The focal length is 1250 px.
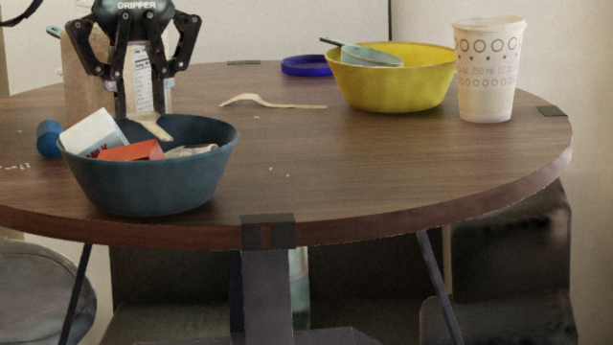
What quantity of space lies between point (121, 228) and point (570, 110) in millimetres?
2019

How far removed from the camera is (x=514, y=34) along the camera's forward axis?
146.8 cm

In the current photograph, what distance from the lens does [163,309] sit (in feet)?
9.13

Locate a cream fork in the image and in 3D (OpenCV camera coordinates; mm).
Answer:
(255, 97), at (-66, -97, 1607)

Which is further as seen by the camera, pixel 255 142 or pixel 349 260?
pixel 349 260

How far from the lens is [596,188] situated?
3063 mm

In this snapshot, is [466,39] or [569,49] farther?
[569,49]

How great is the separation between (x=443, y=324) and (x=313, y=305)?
0.67 m

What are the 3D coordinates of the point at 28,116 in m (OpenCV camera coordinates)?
(-0.353, -0.071, 1.585)

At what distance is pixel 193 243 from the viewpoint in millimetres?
1165

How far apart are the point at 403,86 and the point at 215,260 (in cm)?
134.4

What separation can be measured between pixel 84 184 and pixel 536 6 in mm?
1962

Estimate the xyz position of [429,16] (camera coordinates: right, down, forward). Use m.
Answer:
(0.293, -0.370, 2.973)

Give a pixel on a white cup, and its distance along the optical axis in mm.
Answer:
(499, 44), 1465 mm

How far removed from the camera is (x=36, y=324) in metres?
2.58

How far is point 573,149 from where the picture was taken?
3.04 meters

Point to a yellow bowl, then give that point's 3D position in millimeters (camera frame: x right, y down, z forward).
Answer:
(398, 86), at (113, -104, 1522)

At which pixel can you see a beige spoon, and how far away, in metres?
[141,119], 1.260 metres

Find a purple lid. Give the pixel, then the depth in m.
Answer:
[291, 64], 1.846 m

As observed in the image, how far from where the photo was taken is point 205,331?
2658 millimetres

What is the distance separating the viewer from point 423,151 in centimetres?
138.5

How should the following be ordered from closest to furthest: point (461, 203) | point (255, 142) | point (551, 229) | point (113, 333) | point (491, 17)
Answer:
1. point (461, 203)
2. point (255, 142)
3. point (491, 17)
4. point (551, 229)
5. point (113, 333)
